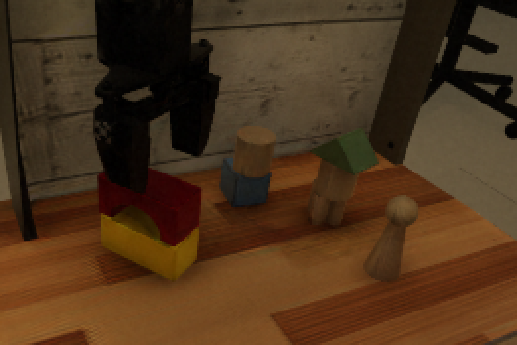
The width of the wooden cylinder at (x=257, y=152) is 28 millimetres.
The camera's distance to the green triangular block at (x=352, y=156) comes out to 369 millimetres.
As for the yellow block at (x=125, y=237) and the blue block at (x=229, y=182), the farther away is the blue block.
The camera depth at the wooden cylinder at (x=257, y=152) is 392 millimetres.
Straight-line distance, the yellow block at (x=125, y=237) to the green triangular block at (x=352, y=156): 161 millimetres.
